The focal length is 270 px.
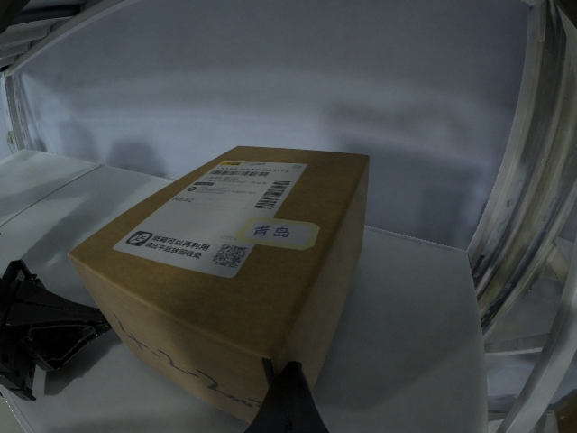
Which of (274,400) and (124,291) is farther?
(124,291)

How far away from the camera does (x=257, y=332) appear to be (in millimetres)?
77

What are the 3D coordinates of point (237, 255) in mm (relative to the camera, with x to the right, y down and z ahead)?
(-21, 16, 111)

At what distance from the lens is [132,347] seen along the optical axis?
0.150 m

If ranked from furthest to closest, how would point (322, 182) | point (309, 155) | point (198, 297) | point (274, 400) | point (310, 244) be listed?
point (309, 155)
point (322, 182)
point (310, 244)
point (198, 297)
point (274, 400)

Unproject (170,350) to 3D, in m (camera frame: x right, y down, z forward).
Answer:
(-0.054, 0.061, 0.105)

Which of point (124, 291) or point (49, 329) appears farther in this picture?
point (49, 329)

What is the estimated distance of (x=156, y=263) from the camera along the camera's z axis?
4.26 inches

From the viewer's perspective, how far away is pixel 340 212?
13.8 centimetres

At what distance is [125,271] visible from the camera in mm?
103

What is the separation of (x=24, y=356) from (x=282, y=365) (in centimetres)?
20.0

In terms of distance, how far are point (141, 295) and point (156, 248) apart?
0.103ft

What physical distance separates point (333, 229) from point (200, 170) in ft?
0.433

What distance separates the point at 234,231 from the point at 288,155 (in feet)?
0.387

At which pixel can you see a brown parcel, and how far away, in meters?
(237, 288), 0.095 meters

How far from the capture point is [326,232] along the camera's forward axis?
0.123 meters

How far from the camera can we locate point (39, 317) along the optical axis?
4.50 inches

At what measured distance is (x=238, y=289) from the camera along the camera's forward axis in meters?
0.094
